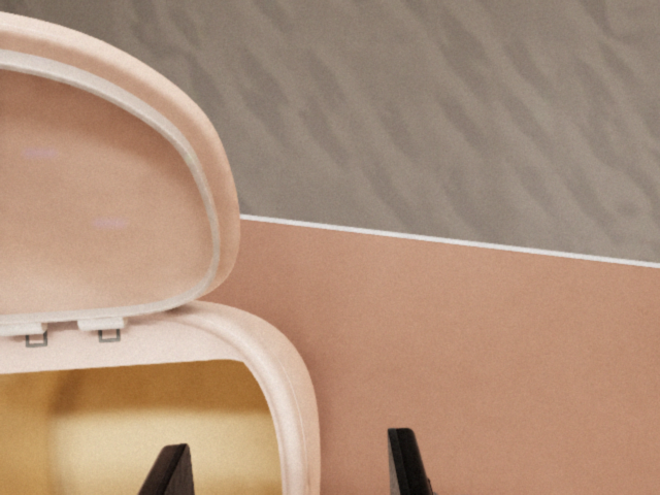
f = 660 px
Relative to the gripper, the spot at pixel (x=78, y=426) is on the left.
The camera sees the spot at pixel (x=136, y=432) at a depth of 306 mm.
From the hand's current position, the spot at pixel (x=136, y=432) is to the left.
